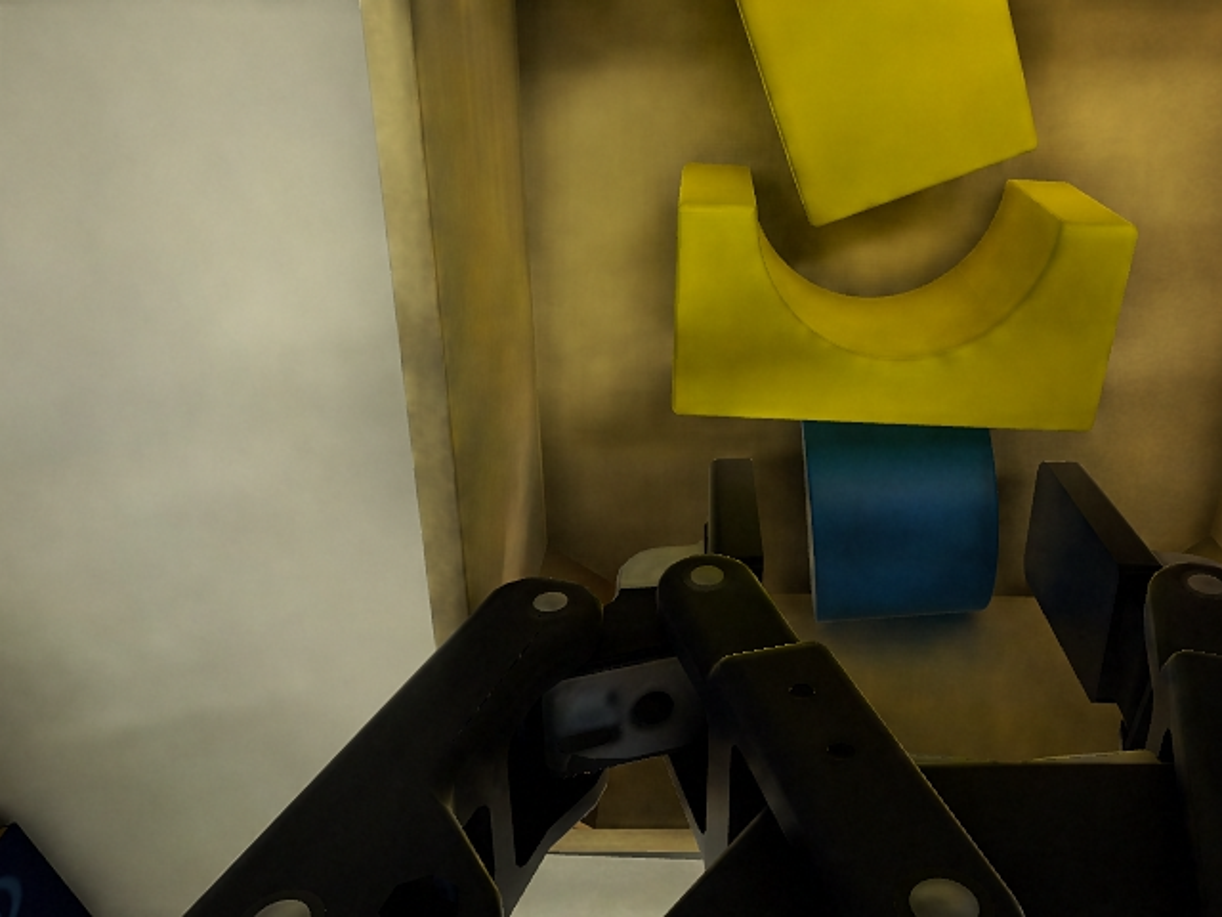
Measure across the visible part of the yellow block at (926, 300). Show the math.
Real size ≈ 6.0 cm
Edge pixels: (676, 288), (1120, 311)
Apparent size = √((1120 - 676)² + (311 - 288)²) = 445 px
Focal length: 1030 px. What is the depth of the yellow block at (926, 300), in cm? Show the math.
Depth = focal length × real size / apparent size = 1030 × 6.0 / 445 = 13.9 cm
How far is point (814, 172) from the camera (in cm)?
12.9
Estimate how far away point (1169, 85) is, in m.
0.154
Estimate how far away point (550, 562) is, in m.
0.184
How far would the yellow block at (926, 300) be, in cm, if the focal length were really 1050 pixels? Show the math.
Depth = focal length × real size / apparent size = 1050 × 6.0 / 445 = 14.2 cm
